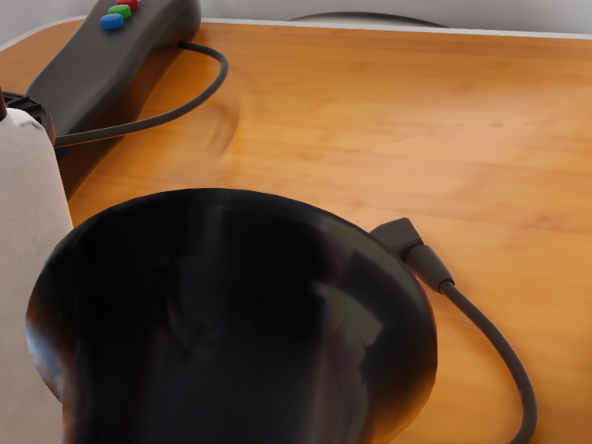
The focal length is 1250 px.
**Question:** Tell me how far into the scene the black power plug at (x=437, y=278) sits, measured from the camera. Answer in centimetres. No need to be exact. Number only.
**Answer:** 53

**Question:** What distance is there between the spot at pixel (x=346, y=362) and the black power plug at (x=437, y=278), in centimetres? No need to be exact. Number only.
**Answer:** 18

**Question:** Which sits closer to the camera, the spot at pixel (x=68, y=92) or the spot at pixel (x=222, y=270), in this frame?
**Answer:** spot at pixel (x=222, y=270)

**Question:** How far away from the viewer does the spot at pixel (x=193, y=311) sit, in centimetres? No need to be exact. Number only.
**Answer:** 35

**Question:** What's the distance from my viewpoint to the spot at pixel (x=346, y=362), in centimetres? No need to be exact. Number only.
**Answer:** 37

